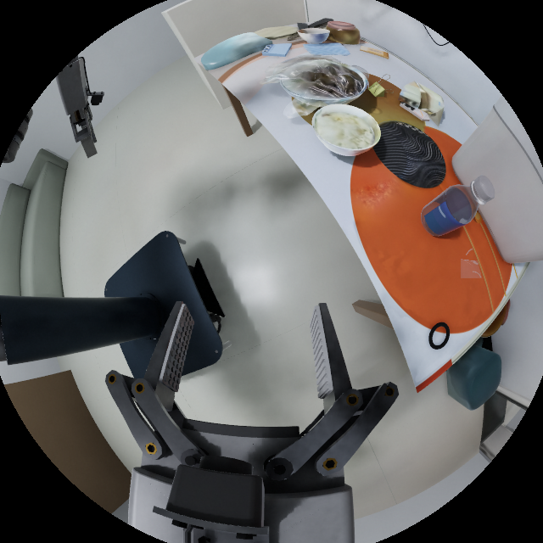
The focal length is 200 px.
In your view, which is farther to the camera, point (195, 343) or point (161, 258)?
point (161, 258)

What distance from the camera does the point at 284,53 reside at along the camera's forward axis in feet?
1.101

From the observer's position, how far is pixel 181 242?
2.519ft

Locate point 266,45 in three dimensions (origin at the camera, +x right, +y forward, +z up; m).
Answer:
(-0.015, 0.348, 0.734)

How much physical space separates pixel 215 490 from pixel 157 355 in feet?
0.269

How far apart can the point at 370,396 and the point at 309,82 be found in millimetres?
445

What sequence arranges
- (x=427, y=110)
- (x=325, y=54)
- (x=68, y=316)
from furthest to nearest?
(x=325, y=54), (x=68, y=316), (x=427, y=110)

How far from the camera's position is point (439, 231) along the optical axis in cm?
22.3

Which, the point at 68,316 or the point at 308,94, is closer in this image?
the point at 308,94

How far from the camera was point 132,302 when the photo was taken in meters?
0.552

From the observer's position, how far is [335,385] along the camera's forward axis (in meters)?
0.082

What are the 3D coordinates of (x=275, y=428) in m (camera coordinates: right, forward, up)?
(0.002, 0.068, -0.068)

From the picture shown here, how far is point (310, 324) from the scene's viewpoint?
5.13 inches

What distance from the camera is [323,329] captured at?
4.24 inches

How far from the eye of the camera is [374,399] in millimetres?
70

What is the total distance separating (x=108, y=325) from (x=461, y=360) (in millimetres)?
1402

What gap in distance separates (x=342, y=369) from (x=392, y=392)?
0.029m
